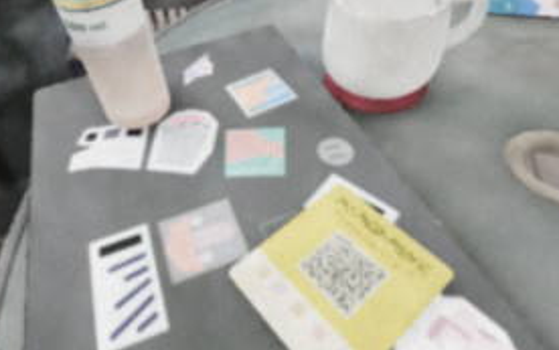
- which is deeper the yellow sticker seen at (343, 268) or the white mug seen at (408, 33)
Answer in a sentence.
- Of the pair the yellow sticker seen at (343, 268) and the white mug seen at (408, 33), the one farther out is the white mug.
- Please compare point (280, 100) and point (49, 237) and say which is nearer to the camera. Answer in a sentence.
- From the camera's viewpoint, the closer of point (280, 100) and point (49, 237) is point (49, 237).
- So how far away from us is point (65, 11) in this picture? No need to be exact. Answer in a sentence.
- The estimated depth of point (65, 11) from the camera is 21 cm.
